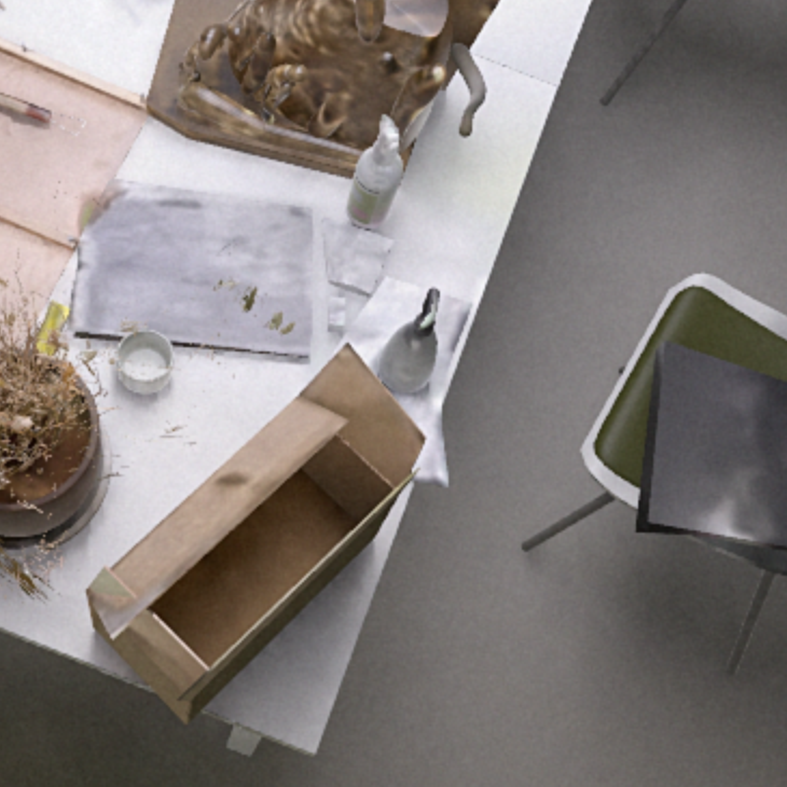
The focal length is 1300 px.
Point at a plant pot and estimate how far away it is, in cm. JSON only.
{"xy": [14, 471], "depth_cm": 162.8}
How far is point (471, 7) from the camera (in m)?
1.936
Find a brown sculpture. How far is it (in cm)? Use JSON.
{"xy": [335, 26], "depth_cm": 194.0}
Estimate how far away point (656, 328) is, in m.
2.378
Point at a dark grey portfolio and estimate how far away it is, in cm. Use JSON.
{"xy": [697, 425], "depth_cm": 221.6}
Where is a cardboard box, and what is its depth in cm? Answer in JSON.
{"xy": [307, 481], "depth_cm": 189.3}
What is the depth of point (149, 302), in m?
1.959
